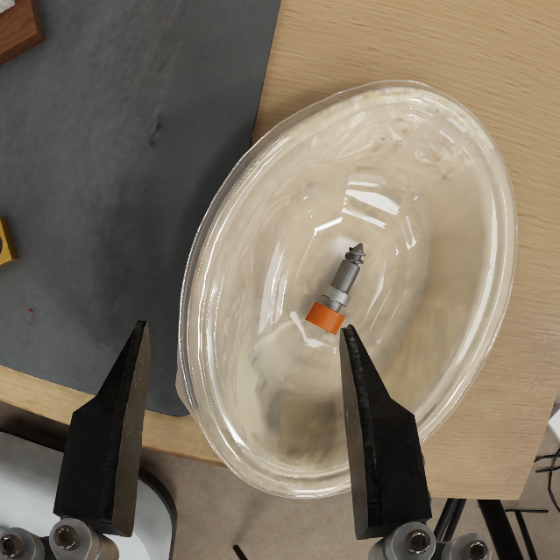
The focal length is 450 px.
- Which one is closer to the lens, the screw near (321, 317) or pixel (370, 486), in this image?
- Pixel (370, 486)
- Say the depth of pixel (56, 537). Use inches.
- 3.0 inches
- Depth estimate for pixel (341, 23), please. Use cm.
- 26.4 centimeters
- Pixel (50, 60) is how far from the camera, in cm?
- 26.1 centimeters
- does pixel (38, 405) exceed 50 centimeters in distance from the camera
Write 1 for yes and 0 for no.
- 0
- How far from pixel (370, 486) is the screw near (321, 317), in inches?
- 6.4 inches
